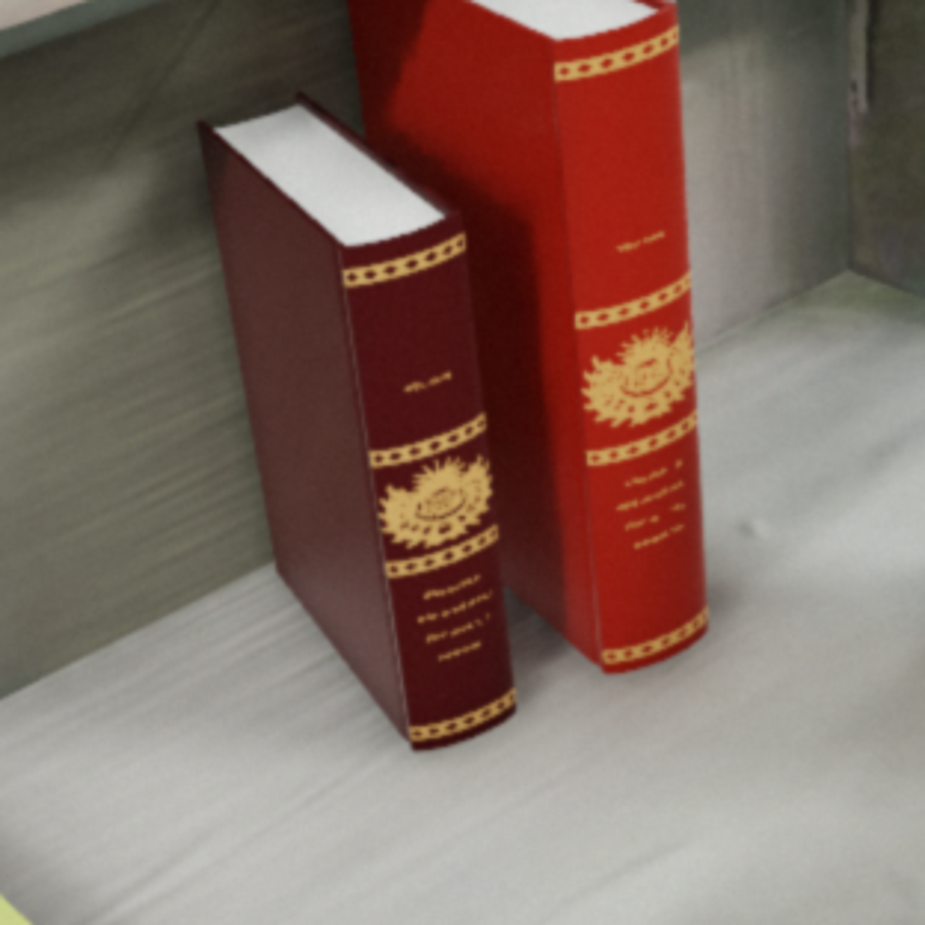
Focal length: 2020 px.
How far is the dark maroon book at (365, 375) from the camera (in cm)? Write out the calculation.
Actual span ~ 26.3 cm
Opposite edges: (317, 104), (432, 750)
Span in the image = sqrt((432 - 317)**2 + (750 - 104)**2) = 656 px
Distance from the camera = focal length * actual span / span in the image = 2020 * 26.3 / 656 = 81.0 cm
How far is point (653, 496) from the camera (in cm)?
79.6
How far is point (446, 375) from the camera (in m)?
0.73
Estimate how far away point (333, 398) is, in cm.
76.1
